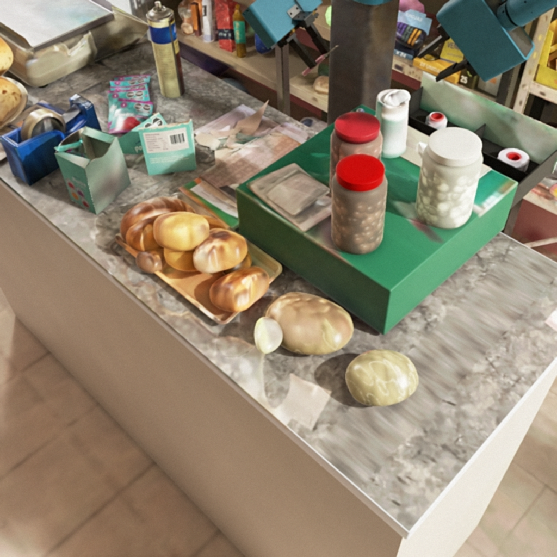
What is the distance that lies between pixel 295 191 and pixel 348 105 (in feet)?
2.10

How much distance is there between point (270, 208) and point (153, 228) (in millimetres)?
230

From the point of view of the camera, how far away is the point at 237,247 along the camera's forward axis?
3.774ft

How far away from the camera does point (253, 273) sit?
3.787 feet

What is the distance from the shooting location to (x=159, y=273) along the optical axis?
1.20 metres

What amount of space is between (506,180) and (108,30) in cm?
110.4

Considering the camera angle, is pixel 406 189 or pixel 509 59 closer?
pixel 509 59

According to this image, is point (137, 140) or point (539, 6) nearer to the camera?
point (539, 6)

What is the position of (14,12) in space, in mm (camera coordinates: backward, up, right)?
(-1692, 695, -688)

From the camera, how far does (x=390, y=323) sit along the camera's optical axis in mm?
1092

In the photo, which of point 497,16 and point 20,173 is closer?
point 497,16

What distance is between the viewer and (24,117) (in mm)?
1551

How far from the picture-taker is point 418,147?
4.096 ft

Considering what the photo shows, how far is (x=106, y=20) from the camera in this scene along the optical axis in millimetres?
1675

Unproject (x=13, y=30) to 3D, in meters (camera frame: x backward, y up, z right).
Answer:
(-1.580, 0.604, -0.645)

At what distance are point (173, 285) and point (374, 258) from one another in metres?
0.37

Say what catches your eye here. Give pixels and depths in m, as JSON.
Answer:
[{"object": "pale green box", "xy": [99, 192], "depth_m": 1.312}, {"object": "grey cloth", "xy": [306, 198], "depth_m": 1.143}, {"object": "golden baked good", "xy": [174, 227], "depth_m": 1.157}]

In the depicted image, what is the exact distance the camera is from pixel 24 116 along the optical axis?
5.096 ft
